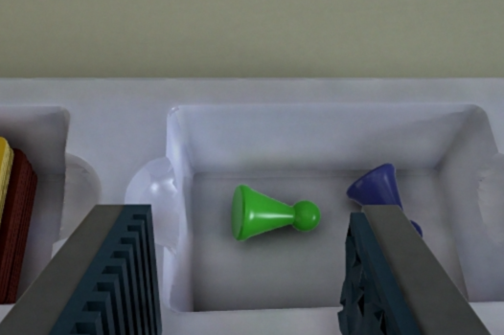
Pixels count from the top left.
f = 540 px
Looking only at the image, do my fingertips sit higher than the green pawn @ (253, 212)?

No.

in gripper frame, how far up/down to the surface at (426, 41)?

For the arm to point straight at the surface at (426, 41), its up/down shift in the end effector's frame is 22 millimetres up.

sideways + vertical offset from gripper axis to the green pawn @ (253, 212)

1 millimetre right, 16 millimetres down.

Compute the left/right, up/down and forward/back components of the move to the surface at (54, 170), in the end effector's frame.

It's 63 millimetres left, 11 millimetres down and 85 millimetres forward in the gripper's frame.

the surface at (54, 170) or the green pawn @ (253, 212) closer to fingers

The green pawn @ (253, 212).

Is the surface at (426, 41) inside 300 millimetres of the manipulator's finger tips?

Yes.

